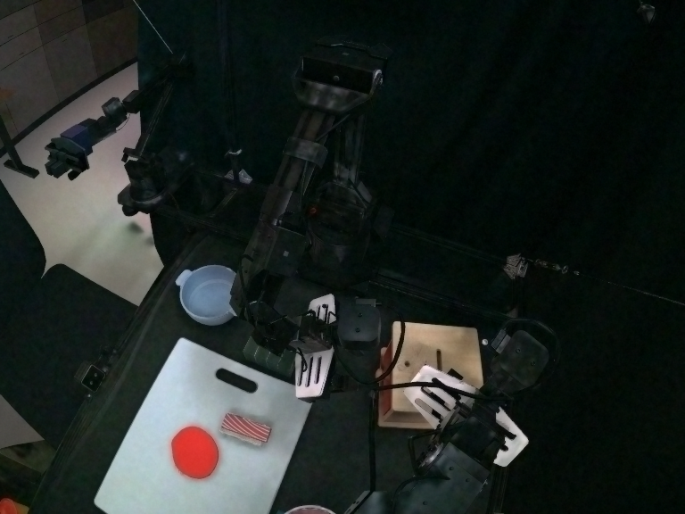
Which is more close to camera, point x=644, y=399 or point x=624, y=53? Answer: Looks like point x=644, y=399.
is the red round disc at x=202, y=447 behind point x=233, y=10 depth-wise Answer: no
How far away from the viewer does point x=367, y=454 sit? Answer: It's 515 millimeters away.
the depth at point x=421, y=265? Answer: 781 millimeters from the camera.
